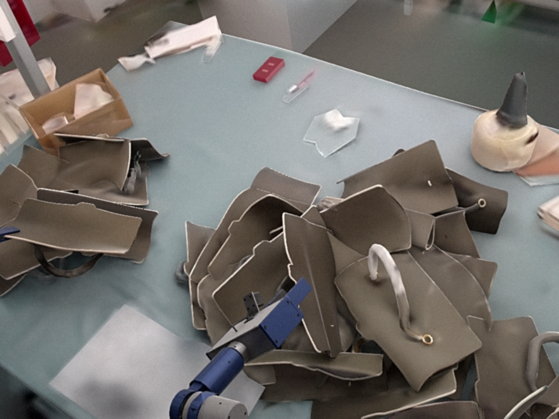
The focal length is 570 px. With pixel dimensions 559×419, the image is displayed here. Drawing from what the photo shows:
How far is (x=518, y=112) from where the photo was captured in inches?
51.80

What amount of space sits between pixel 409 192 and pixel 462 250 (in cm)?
17.2

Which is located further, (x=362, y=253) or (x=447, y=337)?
(x=362, y=253)

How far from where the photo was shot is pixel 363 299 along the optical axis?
1097 millimetres

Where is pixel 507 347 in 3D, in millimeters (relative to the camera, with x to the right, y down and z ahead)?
(410, 248, 1026)

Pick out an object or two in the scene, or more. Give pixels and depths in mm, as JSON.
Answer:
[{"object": "taupe bag panel", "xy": [67, 222], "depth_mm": 1276}]

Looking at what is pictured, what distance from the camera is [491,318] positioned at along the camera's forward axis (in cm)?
102.5

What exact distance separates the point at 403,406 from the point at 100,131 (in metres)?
1.131

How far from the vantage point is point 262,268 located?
118.1 centimetres

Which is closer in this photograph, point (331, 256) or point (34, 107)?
point (331, 256)

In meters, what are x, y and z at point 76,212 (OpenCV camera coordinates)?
(-0.460, 0.007, 1.295)

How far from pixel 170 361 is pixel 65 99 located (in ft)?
3.062

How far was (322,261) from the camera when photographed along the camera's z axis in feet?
3.808

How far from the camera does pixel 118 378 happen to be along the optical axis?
1.164 metres

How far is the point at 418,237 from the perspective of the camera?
1.170m

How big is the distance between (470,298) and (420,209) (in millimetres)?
239

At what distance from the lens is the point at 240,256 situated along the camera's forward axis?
4.138 feet

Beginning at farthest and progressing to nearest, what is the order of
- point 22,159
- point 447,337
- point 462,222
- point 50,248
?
point 22,159
point 50,248
point 462,222
point 447,337
